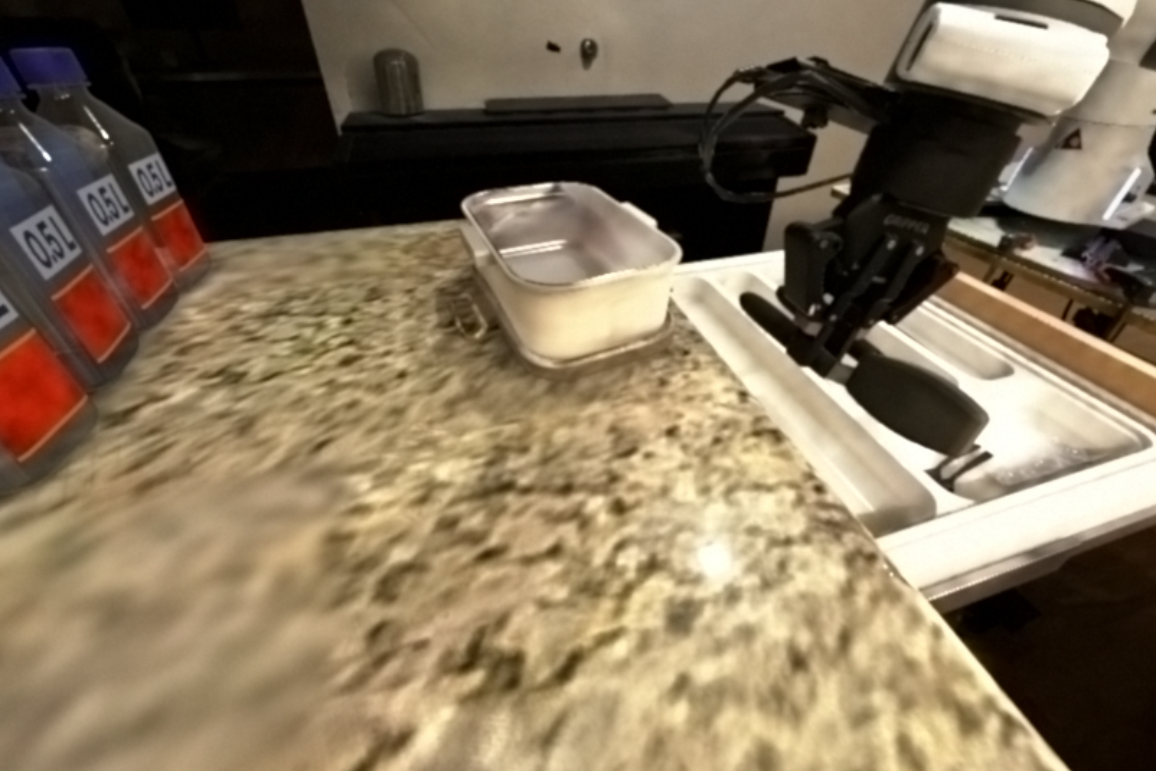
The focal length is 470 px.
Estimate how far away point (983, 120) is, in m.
0.244
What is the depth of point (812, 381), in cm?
42.8
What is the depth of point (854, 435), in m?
0.385
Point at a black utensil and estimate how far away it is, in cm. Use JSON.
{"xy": [952, 428], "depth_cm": 26.0}
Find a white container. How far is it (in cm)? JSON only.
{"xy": [557, 265], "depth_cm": 41.4}
